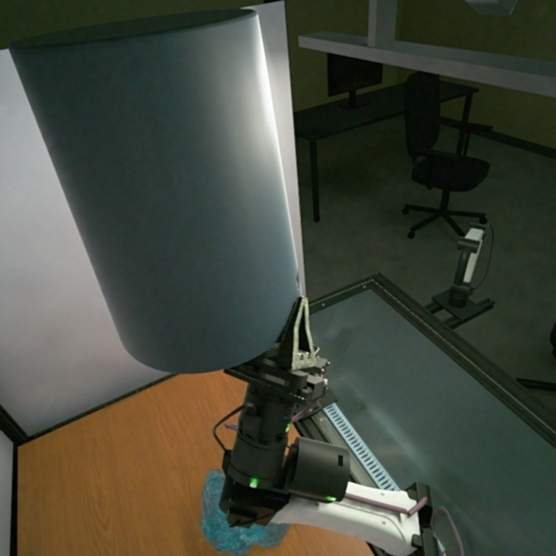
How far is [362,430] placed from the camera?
108.7 cm

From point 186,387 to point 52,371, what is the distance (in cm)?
38.4

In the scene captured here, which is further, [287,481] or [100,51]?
[287,481]

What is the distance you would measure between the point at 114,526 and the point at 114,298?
2.790 ft

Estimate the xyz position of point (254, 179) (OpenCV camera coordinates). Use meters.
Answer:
(-0.019, -0.081, 0.332)

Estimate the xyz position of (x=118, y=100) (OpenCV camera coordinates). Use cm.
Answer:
(-10.4, -11.6, 26.1)

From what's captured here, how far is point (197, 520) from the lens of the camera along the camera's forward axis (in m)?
0.95

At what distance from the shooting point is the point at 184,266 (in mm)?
334

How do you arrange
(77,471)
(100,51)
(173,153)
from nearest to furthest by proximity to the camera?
(100,51) < (173,153) < (77,471)

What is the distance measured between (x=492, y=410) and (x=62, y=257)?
1.20 meters

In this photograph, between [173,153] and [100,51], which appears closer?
[100,51]

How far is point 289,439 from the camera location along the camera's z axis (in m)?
1.09

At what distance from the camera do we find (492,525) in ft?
2.90

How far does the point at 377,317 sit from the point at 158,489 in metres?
0.86

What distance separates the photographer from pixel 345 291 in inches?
60.31

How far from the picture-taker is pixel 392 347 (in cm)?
130.0

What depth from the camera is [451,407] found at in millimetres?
1114
